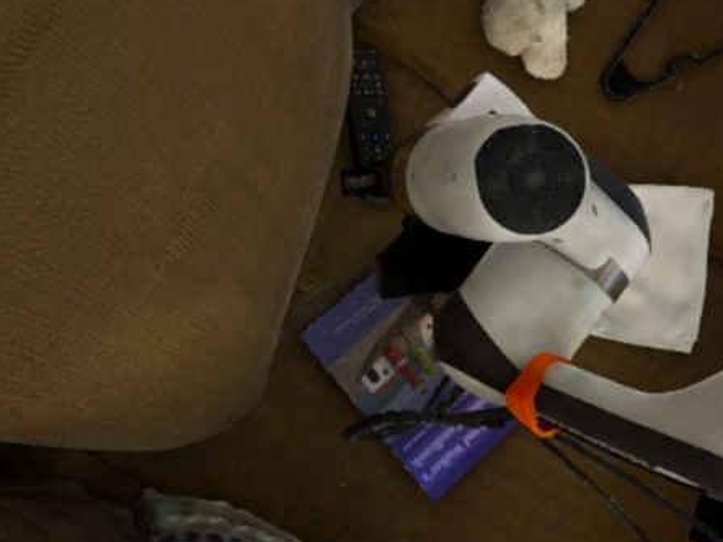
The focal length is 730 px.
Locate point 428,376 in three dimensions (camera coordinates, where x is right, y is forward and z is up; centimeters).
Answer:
(7.1, 77.9, -11.2)

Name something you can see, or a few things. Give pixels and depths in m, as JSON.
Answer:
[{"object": "black clothes hanger", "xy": [614, 77], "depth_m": 0.895}]

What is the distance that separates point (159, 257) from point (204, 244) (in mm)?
40

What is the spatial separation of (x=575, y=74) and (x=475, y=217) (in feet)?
1.627

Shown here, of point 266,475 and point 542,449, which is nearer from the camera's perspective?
point 266,475

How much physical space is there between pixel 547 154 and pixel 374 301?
0.349 meters

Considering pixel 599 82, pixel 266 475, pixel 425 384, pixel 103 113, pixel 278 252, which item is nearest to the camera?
pixel 103 113

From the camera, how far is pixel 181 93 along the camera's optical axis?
0.398 meters

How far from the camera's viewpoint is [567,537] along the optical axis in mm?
805

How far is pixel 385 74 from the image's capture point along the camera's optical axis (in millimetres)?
837

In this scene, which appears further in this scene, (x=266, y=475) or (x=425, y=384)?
(x=425, y=384)

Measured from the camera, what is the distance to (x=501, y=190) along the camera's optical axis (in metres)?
0.455

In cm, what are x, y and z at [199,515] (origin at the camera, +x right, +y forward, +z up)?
(-14.3, 63.8, -21.6)

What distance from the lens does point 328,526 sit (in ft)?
2.442

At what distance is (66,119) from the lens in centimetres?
33.6

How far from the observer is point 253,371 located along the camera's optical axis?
1.905 feet

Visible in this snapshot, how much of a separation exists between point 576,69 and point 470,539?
555 mm

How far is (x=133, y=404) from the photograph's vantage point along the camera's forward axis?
44.3 centimetres
